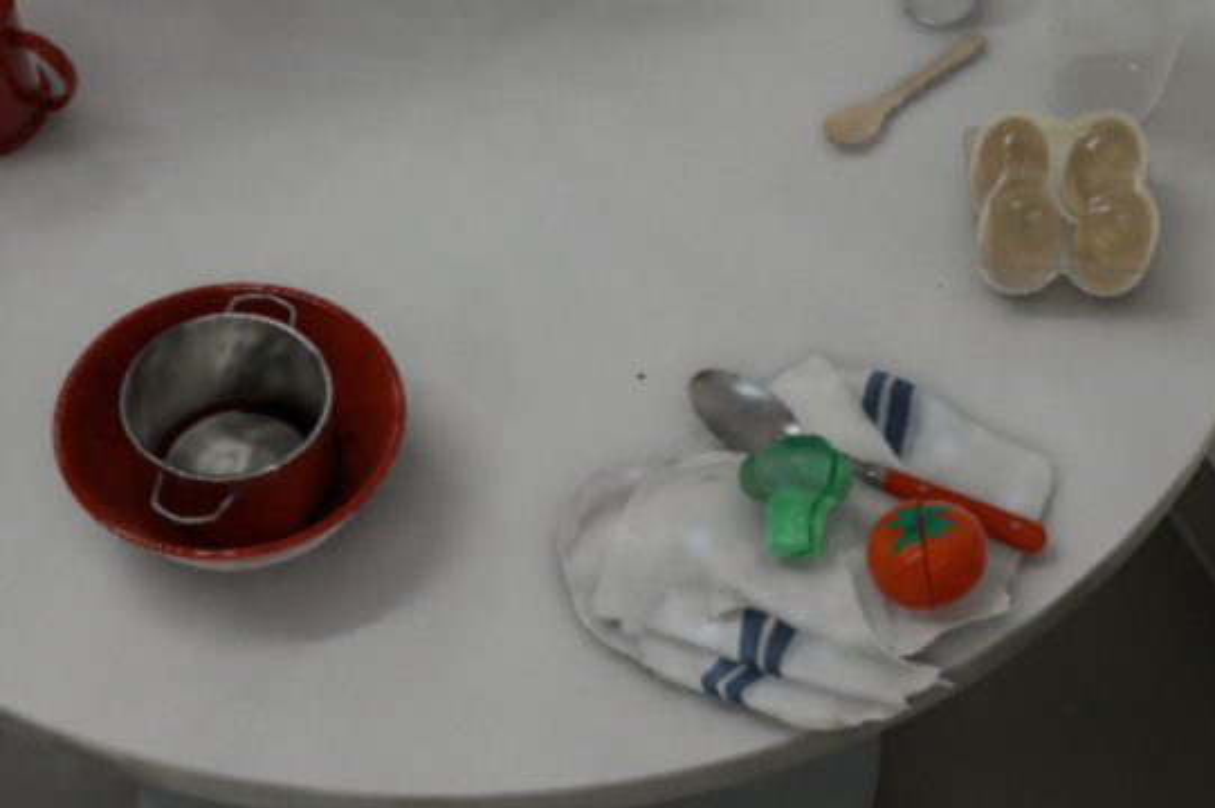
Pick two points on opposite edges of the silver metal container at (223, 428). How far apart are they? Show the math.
Actual size ≈ 9.2 cm
Endpoints: (139, 458), (332, 392)
Size in the image = √((332 - 139)² + (458 - 392)²) = 204 px
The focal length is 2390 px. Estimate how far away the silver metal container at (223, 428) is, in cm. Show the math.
Depth = focal length · actual size / size in the image = 2390 · 9.2 / 204 = 107.8 cm
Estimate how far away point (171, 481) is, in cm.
110.1
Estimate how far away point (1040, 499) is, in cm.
120.5
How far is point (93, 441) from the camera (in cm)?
113.8
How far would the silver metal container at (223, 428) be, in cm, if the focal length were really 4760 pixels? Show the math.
Depth = focal length · actual size / size in the image = 4760 · 9.2 / 204 = 214.7 cm
